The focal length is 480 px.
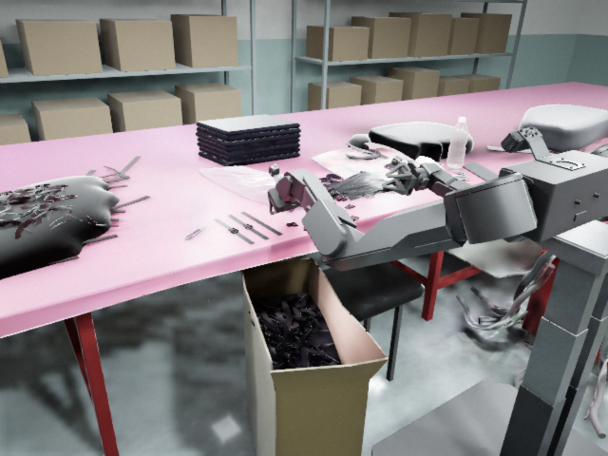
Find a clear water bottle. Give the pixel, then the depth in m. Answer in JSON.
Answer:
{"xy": [459, 148], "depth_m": 2.020}

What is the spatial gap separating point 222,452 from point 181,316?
0.807 m

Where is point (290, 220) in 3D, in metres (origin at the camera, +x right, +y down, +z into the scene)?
(-0.044, -0.023, 1.531)

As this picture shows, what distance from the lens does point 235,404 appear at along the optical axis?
1.781 m

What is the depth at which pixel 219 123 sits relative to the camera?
205.6 cm

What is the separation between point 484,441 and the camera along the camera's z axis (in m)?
1.364

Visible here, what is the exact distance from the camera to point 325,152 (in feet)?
7.351

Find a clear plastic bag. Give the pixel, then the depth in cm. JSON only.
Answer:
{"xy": [255, 185], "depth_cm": 172.0}

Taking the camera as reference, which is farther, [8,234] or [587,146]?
[587,146]

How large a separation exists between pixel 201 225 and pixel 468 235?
86.2cm

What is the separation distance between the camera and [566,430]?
3.752ft

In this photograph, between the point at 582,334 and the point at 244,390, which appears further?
the point at 244,390

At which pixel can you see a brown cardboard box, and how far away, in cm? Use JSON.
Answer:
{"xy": [279, 426], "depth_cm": 116.3}

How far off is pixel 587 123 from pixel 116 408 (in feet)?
8.238

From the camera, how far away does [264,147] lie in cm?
204.6

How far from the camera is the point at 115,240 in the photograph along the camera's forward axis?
137.4cm

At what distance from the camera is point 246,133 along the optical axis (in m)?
1.967

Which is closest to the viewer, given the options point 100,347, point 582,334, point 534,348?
point 582,334

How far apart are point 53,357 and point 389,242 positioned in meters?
1.648

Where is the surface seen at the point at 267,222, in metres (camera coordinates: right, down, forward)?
(-0.116, -0.016, 1.514)
